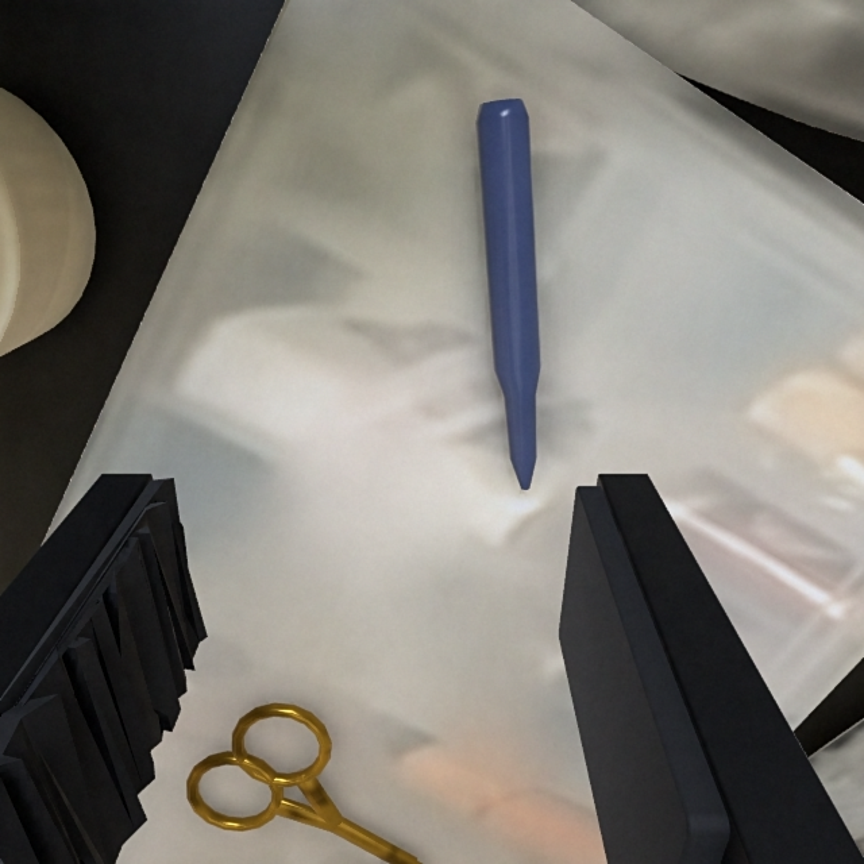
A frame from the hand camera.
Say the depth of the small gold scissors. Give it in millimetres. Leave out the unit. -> 185
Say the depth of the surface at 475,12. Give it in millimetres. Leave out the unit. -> 126
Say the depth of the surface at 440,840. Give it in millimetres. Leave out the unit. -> 192
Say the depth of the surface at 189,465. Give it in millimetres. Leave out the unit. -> 156
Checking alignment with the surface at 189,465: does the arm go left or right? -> left
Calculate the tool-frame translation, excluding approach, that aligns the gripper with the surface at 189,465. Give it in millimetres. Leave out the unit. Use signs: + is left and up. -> 47, -20
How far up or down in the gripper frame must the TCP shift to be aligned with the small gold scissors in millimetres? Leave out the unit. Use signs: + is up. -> -118
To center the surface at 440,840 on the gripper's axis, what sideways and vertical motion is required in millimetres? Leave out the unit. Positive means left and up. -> -10, -129
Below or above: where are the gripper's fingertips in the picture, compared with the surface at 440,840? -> above
